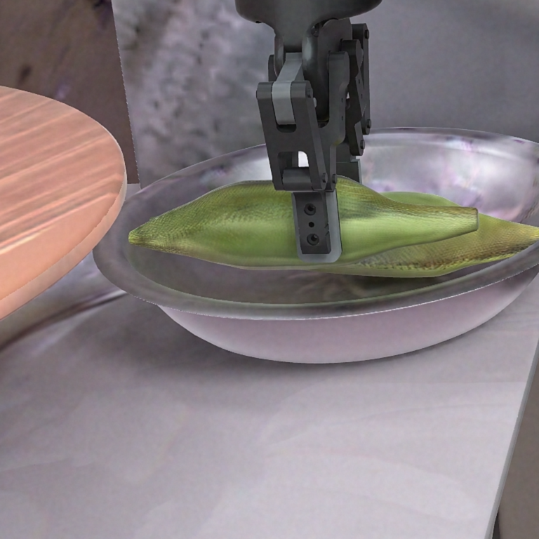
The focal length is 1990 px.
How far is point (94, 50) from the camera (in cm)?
220.2
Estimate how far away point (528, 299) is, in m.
1.091
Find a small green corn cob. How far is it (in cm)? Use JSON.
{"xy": [252, 217], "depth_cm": 102.4}
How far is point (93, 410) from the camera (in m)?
1.029
